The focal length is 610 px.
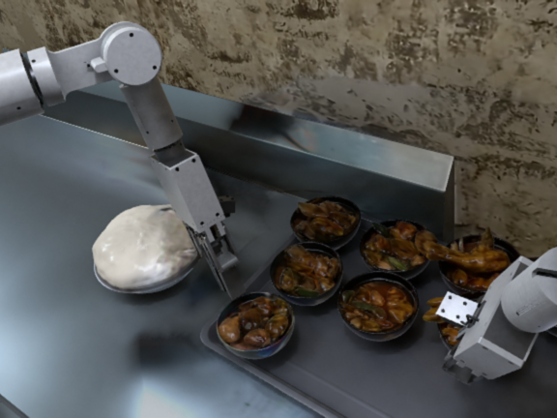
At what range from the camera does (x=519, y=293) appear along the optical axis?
47.0 centimetres

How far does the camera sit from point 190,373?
860 mm

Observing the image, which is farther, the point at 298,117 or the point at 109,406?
the point at 298,117

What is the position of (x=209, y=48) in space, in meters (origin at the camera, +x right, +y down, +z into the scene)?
(-0.121, -0.280, 1.071)

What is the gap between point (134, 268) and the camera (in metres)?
0.937

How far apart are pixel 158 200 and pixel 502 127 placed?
25.54 inches

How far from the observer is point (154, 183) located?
122.9 cm

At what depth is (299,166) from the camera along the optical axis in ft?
3.457

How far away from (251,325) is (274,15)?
46.4cm

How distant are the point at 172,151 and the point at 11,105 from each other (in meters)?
0.196

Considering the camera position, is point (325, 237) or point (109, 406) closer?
point (109, 406)

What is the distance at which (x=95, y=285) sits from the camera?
40.68 inches

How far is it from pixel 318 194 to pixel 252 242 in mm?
142

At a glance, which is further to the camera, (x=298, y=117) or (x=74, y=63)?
(x=298, y=117)

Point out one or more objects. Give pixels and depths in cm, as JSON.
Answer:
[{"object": "chicken drumstick", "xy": [479, 253], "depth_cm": 83.4}, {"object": "food portion", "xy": [407, 252], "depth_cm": 88.8}]

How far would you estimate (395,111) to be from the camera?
90.9cm

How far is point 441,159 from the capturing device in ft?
2.948

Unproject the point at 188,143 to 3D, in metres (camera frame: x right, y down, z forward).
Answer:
(-0.181, -0.131, 1.225)
